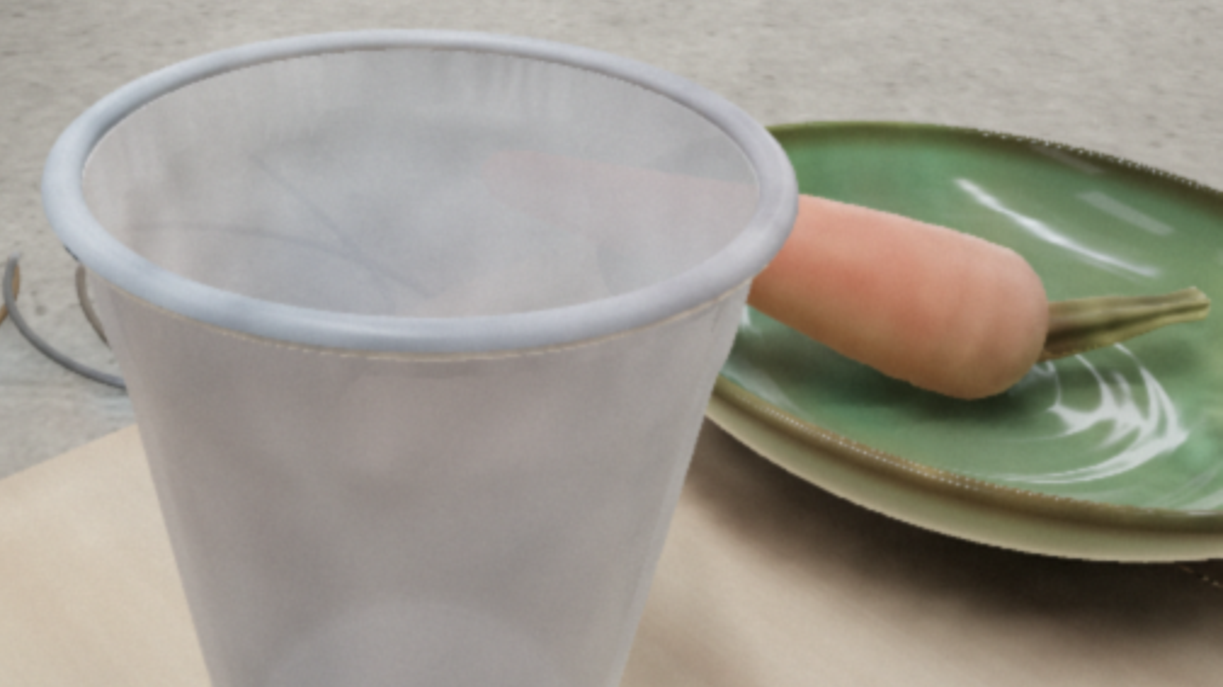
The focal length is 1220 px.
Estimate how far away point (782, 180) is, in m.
0.16
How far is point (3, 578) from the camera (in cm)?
26.3
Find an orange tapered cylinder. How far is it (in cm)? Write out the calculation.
Pixel: (840, 268)
Endpoints: (955, 397), (993, 243)
Span in the image = √((993 − 955)² + (397 − 243)²) = 159 px
Physical span ≈ 4.0 cm
Depth = focal length × physical span / span in the image = 1220 × 4.0 / 159 = 30.7 cm
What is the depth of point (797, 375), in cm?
32.4
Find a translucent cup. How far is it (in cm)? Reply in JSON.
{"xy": [498, 358], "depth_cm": 13.2}
